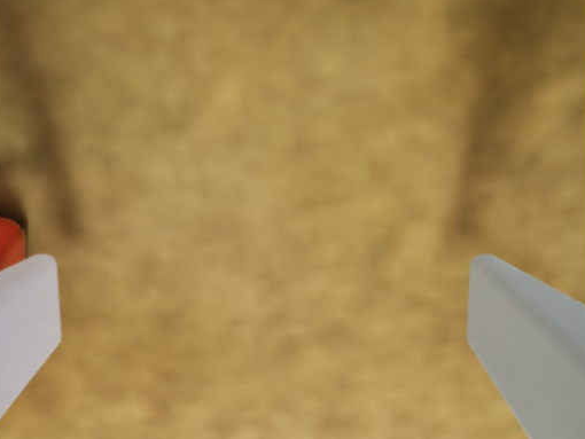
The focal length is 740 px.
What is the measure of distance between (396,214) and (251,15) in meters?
0.05

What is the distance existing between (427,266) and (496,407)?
4.4cm

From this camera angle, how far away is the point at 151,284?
0.17 m

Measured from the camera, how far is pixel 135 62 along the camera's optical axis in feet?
0.48

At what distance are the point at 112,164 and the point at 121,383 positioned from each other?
5.6 centimetres

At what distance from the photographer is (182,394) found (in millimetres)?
178

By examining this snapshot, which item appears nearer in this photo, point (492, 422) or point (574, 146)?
point (574, 146)

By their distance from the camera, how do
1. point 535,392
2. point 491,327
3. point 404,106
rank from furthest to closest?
1. point 404,106
2. point 491,327
3. point 535,392

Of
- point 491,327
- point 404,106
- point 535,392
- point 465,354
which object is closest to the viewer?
point 535,392

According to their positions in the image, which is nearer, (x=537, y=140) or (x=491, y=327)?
(x=491, y=327)

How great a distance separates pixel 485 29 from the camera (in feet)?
0.47

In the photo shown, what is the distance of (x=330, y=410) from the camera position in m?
0.18

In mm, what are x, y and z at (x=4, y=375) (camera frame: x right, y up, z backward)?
(-45, -24, -115)

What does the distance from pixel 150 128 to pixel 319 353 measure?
66 millimetres

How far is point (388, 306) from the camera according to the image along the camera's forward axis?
169 mm

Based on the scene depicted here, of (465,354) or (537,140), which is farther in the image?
(465,354)

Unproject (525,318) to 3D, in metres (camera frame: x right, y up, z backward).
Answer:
(0.035, -0.015, -0.109)

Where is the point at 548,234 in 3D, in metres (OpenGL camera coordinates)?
(0.056, -0.003, -0.162)

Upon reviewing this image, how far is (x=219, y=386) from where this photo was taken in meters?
0.18

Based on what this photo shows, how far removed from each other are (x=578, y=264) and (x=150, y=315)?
97 millimetres

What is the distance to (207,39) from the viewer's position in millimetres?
144

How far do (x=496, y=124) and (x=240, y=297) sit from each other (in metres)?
0.07

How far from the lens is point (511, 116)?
0.15 metres
